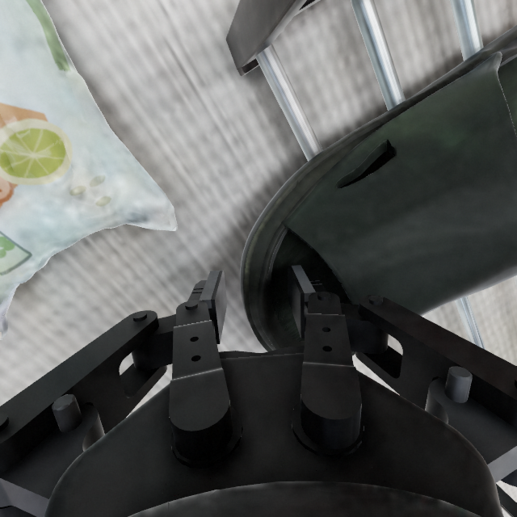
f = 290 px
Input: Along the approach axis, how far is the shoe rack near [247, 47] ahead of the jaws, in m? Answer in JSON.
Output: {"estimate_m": 0.017}
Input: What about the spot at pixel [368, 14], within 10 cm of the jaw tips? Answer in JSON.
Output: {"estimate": false}
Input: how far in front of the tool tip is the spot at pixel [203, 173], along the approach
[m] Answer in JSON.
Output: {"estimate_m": 0.036}
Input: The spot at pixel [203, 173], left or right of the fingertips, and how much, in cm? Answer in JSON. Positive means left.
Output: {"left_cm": 3.0}
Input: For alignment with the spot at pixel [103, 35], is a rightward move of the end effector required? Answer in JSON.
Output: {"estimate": false}
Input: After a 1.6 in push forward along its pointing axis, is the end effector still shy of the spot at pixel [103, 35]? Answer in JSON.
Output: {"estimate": false}
